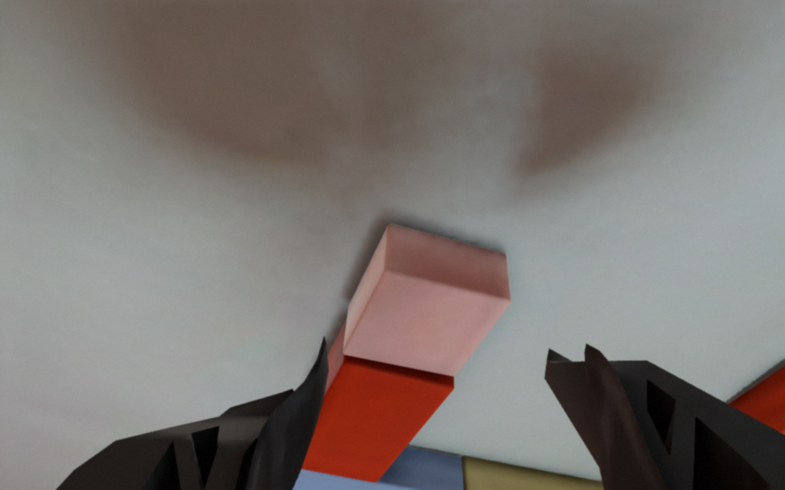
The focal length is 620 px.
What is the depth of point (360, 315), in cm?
13.4
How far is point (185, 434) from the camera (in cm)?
8.1
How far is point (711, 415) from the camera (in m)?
0.08
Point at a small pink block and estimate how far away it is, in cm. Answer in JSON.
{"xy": [456, 282], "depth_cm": 12.8}
